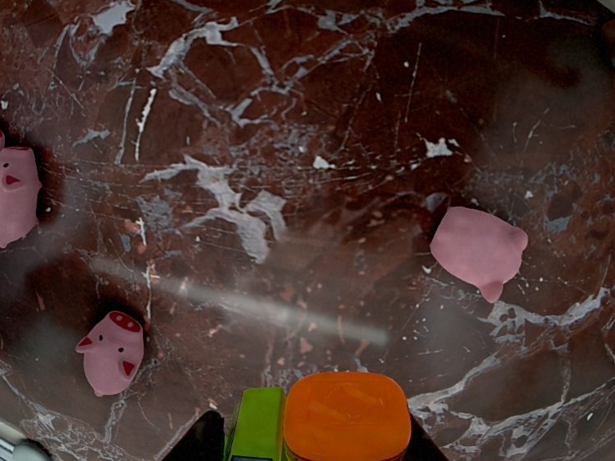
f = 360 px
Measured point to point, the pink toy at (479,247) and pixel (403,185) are 4 centimetres apart.
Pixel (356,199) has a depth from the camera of 15 centimetres.
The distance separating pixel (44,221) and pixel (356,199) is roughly 16 centimetres.
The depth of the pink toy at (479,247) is 13 centimetres.
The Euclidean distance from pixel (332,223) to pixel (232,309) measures 6 centimetres.
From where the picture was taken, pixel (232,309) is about 16 centimetres away.
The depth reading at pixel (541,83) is 13 centimetres.
